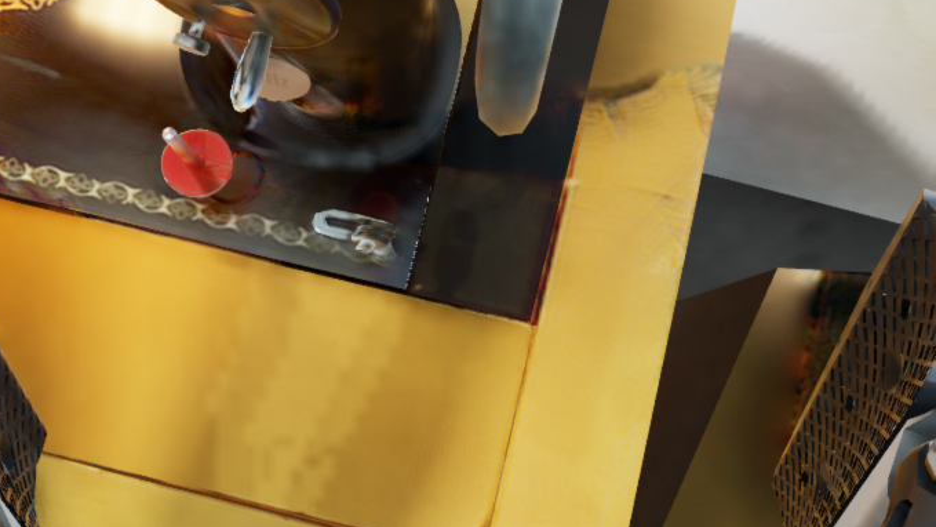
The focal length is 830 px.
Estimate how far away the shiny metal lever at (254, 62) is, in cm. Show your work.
True size ≈ 2.3 cm
Opposite edges: (238, 111), (264, 33)
Size in pixels = √((264 - 238)² + (111 - 33)²) = 82 px
Distance = focal length × true size / size in pixels = 830 × 2.3 / 82 = 23.3 cm
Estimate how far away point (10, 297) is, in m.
0.323
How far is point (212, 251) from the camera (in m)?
0.324
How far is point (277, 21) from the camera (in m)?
0.214
